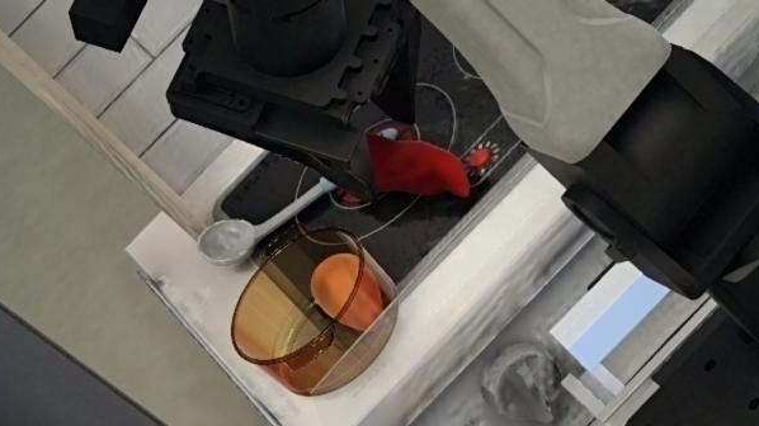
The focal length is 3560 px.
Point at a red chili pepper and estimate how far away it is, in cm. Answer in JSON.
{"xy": [420, 166], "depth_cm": 184.7}
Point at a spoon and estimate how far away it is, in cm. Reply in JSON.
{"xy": [221, 240], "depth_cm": 194.6}
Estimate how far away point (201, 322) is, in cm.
193.2
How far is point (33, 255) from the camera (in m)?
3.44
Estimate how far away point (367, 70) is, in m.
1.78
